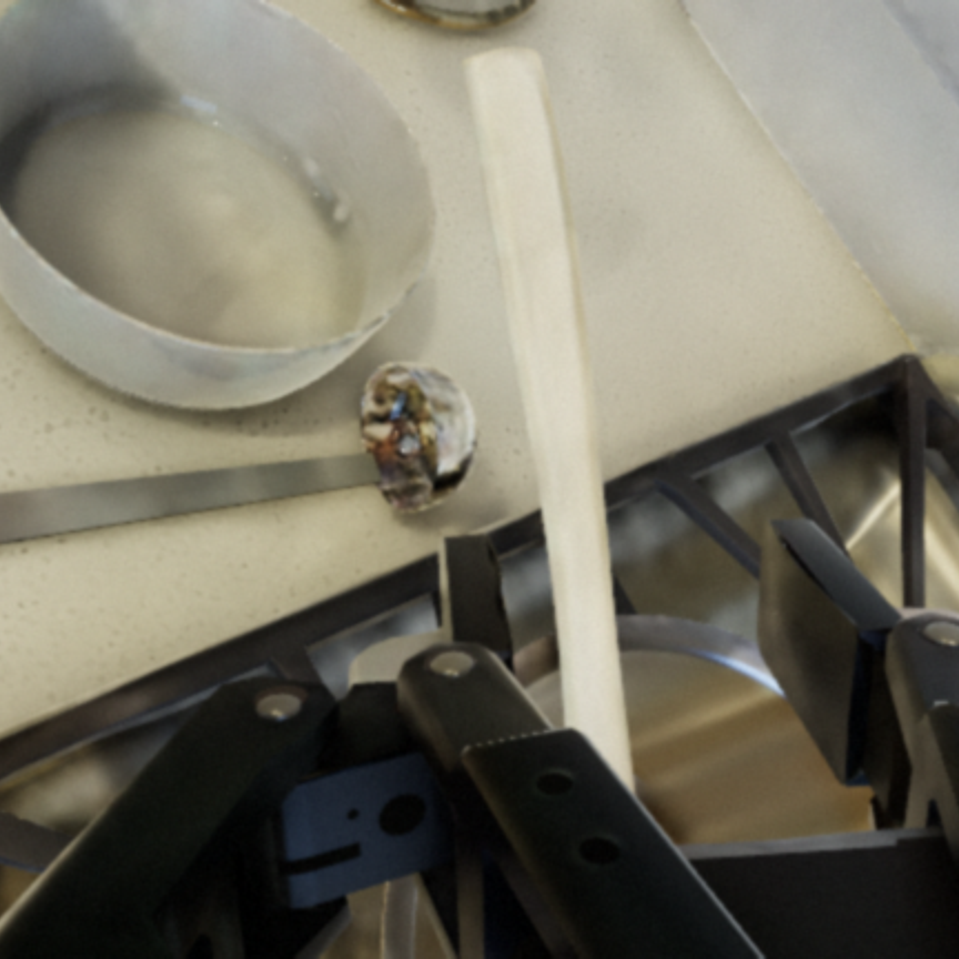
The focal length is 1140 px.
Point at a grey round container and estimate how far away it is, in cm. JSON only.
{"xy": [183, 209], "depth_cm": 48.0}
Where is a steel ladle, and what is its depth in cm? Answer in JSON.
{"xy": [416, 447], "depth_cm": 47.4}
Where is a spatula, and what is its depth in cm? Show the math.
Position in the image: (547, 263)
Endpoints: (526, 427), (597, 416)
Size in pixels = sqrt((597 - 526)^2 + (427 - 416)^2) = 72 px
Actual size ≈ 1.7 cm
Distance = focal length * actual size / size in pixels = 1140 * 1.7 / 72 = 26.9 cm
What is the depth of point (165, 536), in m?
0.419
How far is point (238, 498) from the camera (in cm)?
43.3
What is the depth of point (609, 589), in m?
0.283
